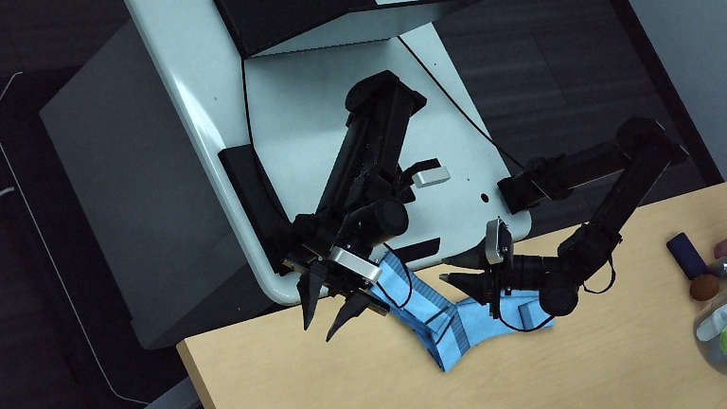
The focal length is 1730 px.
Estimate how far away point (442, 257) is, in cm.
303.5
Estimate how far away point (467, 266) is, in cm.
280.4
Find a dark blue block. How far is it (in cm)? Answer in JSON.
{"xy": [691, 261], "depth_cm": 345.4}
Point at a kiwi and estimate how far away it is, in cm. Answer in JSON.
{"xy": [701, 286], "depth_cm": 339.9}
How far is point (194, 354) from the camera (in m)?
2.565
